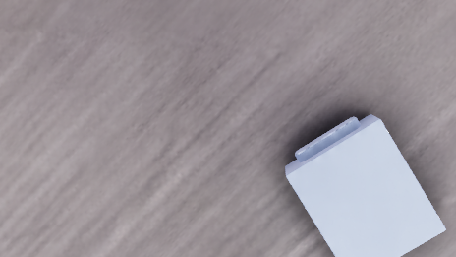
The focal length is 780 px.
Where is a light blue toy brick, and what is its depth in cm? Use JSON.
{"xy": [341, 201], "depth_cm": 14.4}
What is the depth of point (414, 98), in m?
0.15
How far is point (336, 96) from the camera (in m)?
0.15
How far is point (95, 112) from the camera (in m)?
0.16
